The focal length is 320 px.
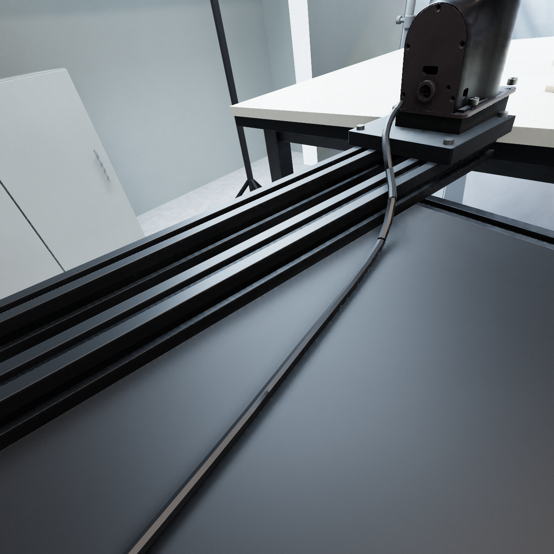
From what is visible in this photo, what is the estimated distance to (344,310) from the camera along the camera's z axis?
202mm

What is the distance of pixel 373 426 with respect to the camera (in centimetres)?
14.4

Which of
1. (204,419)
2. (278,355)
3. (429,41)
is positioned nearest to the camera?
(204,419)

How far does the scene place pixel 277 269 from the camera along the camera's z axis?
0.237 meters

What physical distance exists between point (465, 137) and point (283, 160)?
47.6 centimetres

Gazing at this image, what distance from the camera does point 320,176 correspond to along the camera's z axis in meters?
0.313

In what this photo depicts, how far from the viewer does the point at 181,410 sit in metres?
0.164

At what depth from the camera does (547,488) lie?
0.387ft

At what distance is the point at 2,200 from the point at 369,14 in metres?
1.510

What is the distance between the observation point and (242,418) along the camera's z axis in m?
0.148

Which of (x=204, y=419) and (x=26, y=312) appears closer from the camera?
(x=204, y=419)

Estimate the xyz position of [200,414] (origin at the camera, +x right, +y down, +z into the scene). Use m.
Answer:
(-0.039, 0.070, 0.161)

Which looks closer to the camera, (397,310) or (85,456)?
(85,456)

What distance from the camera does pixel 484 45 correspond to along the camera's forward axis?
27.1cm

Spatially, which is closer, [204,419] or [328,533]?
[328,533]

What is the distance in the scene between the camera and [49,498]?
0.459ft

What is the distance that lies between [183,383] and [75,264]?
5.057 ft

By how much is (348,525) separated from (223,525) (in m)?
0.047

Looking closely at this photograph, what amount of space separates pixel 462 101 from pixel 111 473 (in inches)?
14.88

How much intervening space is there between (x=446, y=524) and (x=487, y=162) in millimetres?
460

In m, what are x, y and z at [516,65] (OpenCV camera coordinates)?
(0.431, -0.380, 0.572)

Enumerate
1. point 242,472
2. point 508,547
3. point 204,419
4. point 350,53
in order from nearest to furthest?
point 508,547, point 242,472, point 204,419, point 350,53

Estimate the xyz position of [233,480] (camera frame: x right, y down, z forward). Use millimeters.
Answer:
(-18, 87, 135)
